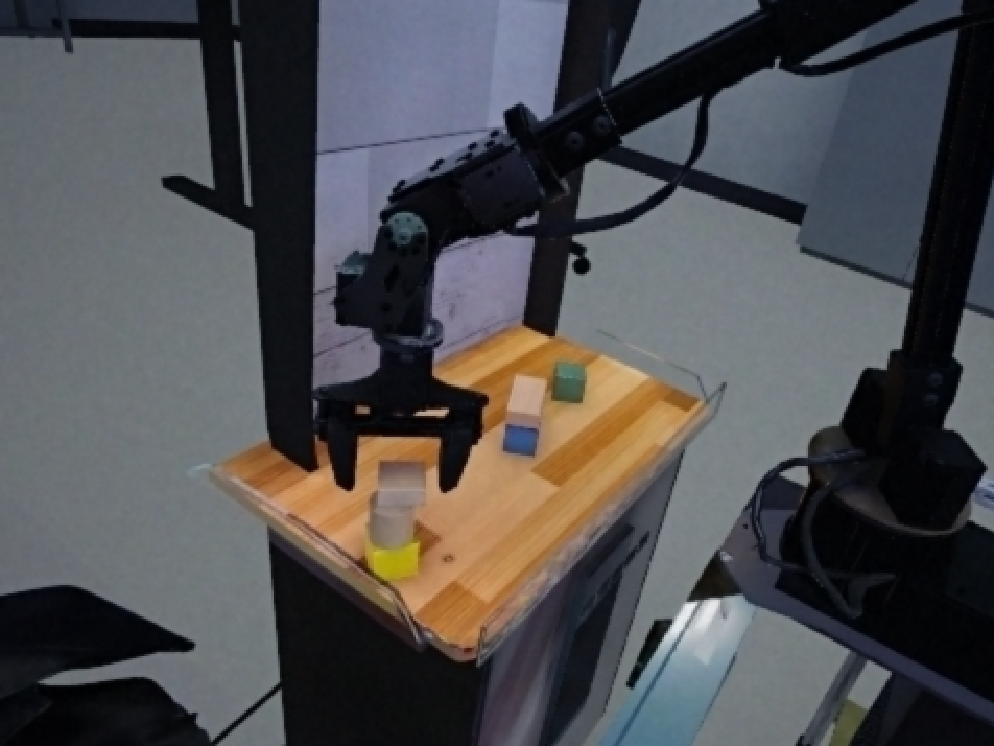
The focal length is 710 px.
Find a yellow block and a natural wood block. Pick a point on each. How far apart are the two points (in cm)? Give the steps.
Yellow block: at (406, 554), depth ≈ 46.7 cm
Natural wood block: at (395, 485), depth ≈ 44.3 cm
Difference across the image ≈ 4.9 cm
Depth difference = 46.7 - 44.3 = 2.4 cm
Total distance = √(difference across the image² + depth difference²) = √(4.9² + 2.4²) = 5.5 cm
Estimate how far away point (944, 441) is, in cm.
40.6
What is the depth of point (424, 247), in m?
0.35
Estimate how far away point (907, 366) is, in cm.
40.2
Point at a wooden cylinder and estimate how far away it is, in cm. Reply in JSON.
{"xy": [397, 525], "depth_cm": 44.6}
